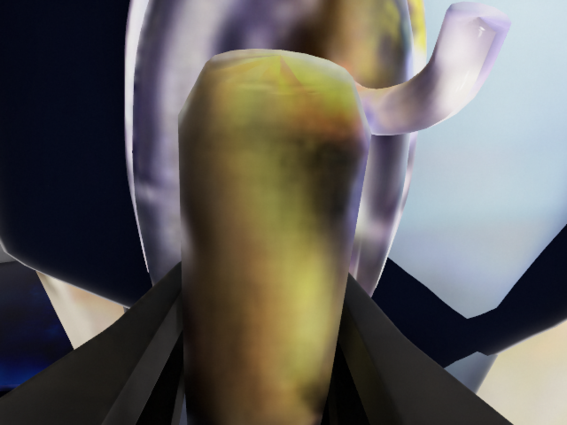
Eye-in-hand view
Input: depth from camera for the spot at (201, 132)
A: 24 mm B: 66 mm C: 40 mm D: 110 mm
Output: B
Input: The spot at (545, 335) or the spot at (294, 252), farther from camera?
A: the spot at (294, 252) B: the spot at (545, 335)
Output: B
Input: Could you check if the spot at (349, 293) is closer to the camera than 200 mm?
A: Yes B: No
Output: A
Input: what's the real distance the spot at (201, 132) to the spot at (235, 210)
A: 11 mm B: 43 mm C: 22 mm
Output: A
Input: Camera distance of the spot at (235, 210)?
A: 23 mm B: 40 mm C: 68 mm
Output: C
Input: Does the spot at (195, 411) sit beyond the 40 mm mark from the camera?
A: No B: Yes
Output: B
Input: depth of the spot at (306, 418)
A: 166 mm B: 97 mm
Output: B
